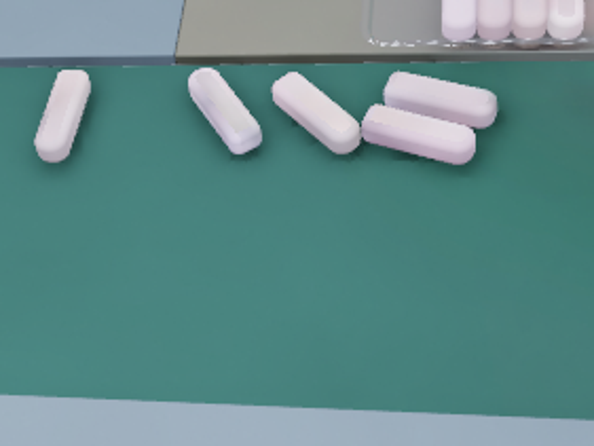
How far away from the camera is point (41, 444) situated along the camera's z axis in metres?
1.02

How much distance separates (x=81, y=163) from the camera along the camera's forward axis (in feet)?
3.96

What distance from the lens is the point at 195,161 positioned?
3.923 feet

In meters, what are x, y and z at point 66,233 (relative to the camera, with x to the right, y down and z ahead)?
(-0.199, 0.009, 1.159)

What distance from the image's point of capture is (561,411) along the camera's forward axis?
3.345 feet

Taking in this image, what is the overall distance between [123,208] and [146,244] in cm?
4.6

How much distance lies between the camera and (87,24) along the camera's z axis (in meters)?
1.29

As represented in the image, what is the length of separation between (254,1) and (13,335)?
16.04 inches

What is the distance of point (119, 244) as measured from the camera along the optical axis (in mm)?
1148

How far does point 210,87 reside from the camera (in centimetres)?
121.3

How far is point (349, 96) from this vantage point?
1.23m

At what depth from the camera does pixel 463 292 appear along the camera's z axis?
3.576 ft

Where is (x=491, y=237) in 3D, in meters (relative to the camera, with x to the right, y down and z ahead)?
(0.157, 0.013, 1.120)

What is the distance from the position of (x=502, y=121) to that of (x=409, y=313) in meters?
0.21

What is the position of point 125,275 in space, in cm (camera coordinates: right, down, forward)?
(-14.3, 4.4, 112.7)

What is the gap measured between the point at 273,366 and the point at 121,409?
124 millimetres
